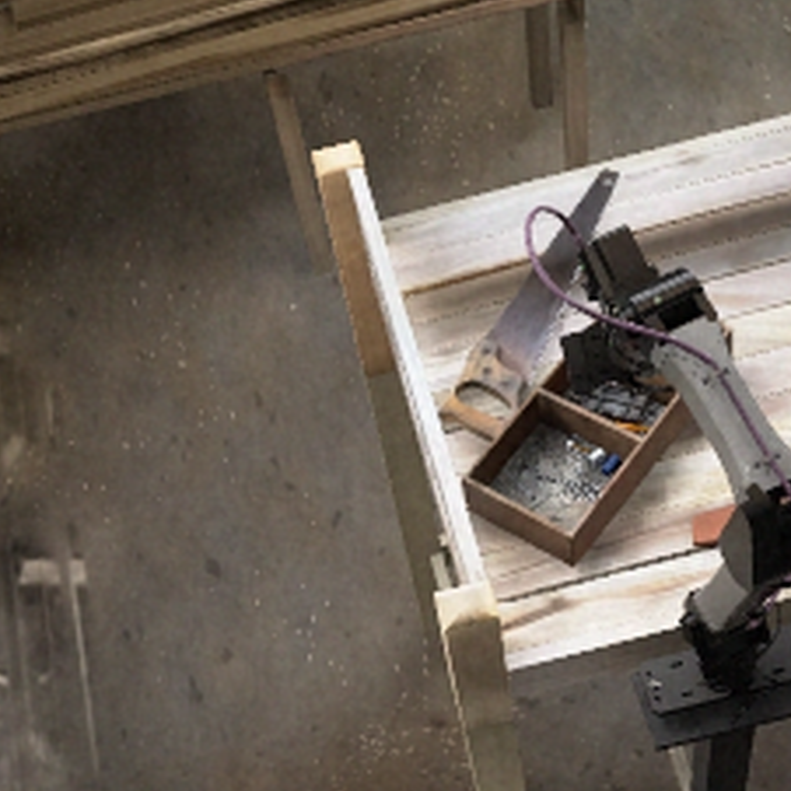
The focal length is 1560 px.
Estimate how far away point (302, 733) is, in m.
3.28
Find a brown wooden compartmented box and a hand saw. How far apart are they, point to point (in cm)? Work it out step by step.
Brown wooden compartmented box: pixel (533, 425), depth ≈ 207.9 cm
Hand saw: pixel (498, 358), depth ≈ 214.9 cm
Gap across the image ≈ 10.7 cm
Depth gap = 214.9 − 207.9 = 7.0 cm
Straight-line distance = √(gap across the image² + depth gap²) = √(10.7² + 7.0²) = 12.8 cm
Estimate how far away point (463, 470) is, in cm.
207.8
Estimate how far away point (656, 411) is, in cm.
207.5
